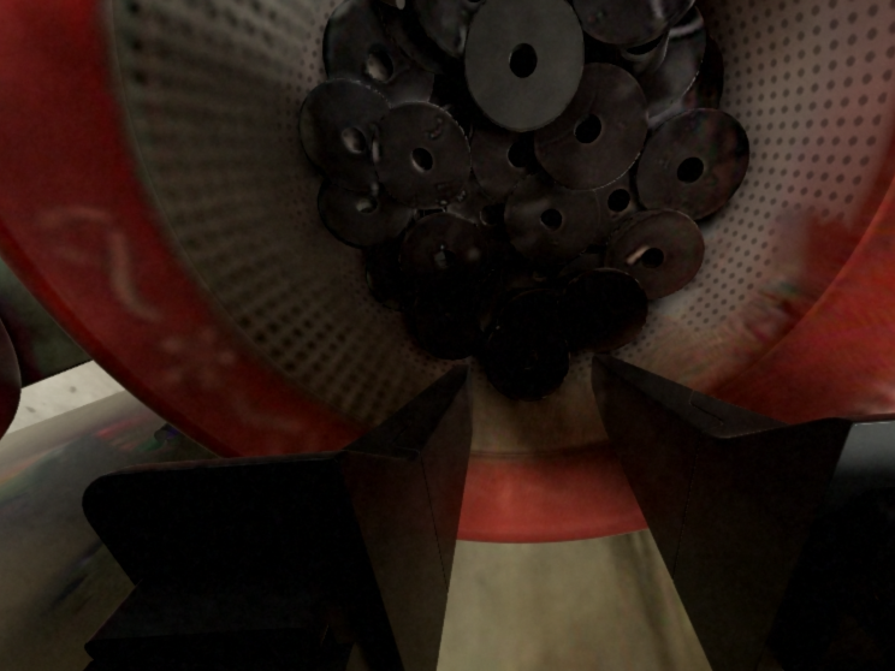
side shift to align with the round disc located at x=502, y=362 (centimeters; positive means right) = -0.8
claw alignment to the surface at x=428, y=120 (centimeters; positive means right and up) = (-3.0, 7.0)
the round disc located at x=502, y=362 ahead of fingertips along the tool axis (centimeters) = 1.8
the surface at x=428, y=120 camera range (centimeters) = 10.9
